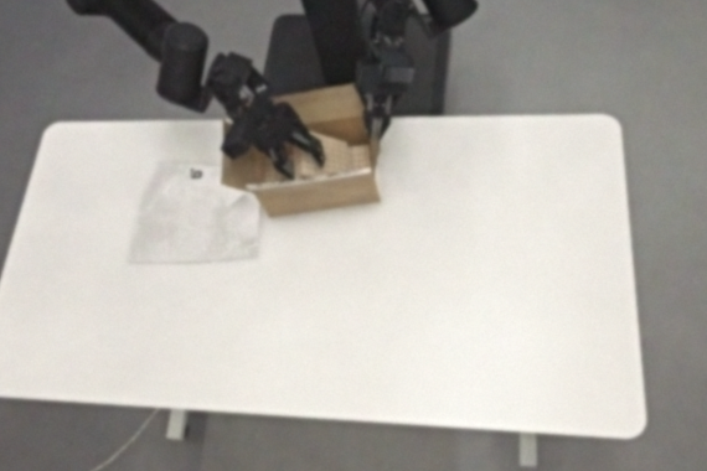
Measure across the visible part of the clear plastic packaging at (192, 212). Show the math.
Real size ~ 25.3 cm
Endpoints: (137, 212), (259, 212)
Size in the image = 259 - 137 = 122 px
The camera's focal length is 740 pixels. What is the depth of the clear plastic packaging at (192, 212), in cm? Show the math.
Distance = focal length * real size / size in the image = 740 * 25.3 / 122 = 153.5 cm
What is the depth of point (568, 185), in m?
1.36
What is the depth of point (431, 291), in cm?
132.5
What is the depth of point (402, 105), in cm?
216.3
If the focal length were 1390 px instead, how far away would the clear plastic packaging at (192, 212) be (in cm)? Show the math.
Distance = focal length * real size / size in the image = 1390 * 25.3 / 122 = 288.3 cm
